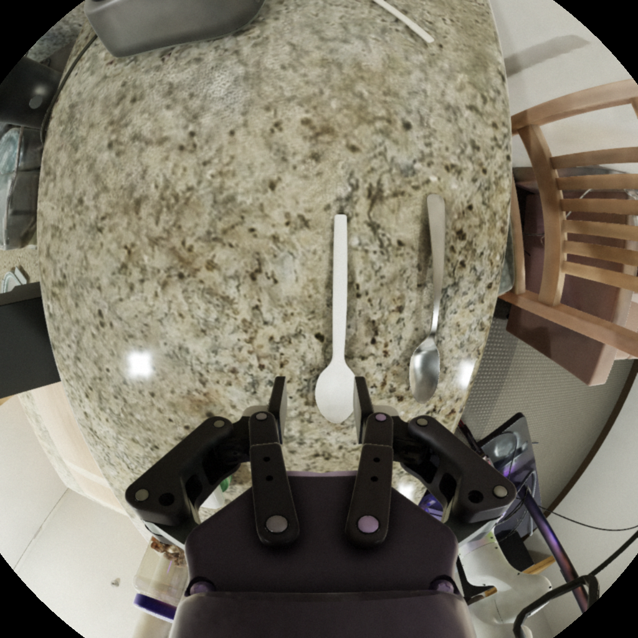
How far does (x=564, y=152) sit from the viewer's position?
1.746 feet

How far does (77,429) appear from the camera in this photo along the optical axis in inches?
14.80

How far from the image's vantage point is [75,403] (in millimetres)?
249

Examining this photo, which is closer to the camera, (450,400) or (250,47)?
(250,47)

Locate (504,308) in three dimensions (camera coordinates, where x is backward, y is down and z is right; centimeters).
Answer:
(-122.7, -5.8, 99.6)

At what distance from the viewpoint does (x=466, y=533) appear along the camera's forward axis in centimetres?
6.0

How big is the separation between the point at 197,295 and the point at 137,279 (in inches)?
2.48

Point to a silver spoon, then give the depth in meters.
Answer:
(427,366), 0.227 meters

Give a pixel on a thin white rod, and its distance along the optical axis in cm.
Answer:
(427, 38), 13.3 cm

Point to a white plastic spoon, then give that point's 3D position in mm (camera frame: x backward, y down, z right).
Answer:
(328, 384), at (-229, 56, 8)

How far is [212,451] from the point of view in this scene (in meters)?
0.112

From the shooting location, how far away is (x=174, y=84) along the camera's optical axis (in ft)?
0.490

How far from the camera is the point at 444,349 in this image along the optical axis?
22.5 cm

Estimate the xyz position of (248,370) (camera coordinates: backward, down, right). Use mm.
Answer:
(-230, 45, -62)

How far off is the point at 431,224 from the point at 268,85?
17.0 cm

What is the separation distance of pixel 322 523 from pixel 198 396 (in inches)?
8.25

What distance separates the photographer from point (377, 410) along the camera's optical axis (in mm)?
127

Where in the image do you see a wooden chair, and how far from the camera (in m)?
(557, 266), 0.439 m

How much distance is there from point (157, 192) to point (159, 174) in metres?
0.016

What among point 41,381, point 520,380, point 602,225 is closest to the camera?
point 41,381

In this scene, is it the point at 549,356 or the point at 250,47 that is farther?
the point at 549,356
